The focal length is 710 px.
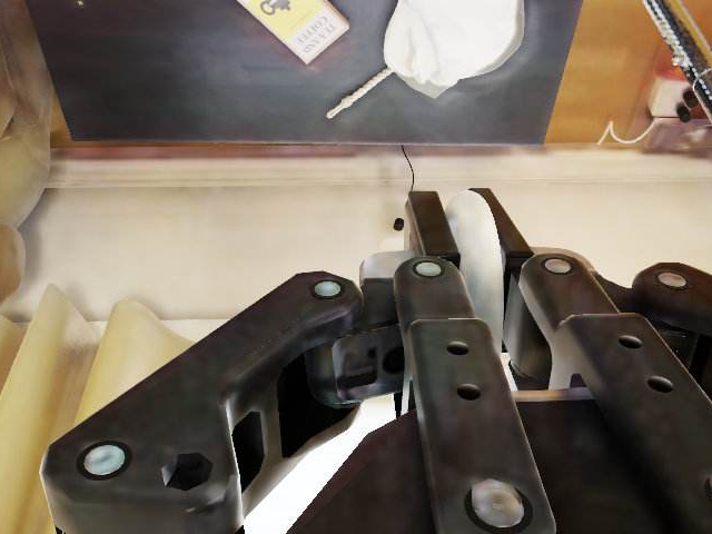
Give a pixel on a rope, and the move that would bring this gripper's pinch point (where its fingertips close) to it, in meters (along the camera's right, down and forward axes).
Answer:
(381,76), offset (0.022, -0.325, 1.073)

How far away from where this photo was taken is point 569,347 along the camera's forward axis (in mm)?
104

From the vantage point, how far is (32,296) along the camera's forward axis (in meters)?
1.597

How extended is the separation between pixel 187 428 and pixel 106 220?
1.786m

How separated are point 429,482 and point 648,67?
1.906 metres

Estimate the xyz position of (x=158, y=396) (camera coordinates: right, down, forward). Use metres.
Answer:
(-0.026, 0.017, 0.094)

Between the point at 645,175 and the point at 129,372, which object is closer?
the point at 129,372

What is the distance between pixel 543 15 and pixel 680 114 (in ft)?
2.529

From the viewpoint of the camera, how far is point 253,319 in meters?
0.110

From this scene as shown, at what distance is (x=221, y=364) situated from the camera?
101 millimetres

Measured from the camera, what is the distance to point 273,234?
173.7 cm

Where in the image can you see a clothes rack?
[695, 56]

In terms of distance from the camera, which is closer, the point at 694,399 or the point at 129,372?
the point at 694,399

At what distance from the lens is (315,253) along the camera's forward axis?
1.694 m

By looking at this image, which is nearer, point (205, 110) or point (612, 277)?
point (205, 110)

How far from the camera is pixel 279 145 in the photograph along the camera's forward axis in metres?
1.927

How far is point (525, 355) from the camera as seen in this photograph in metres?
0.132

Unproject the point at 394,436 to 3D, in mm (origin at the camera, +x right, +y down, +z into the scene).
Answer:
(5, 22, 93)
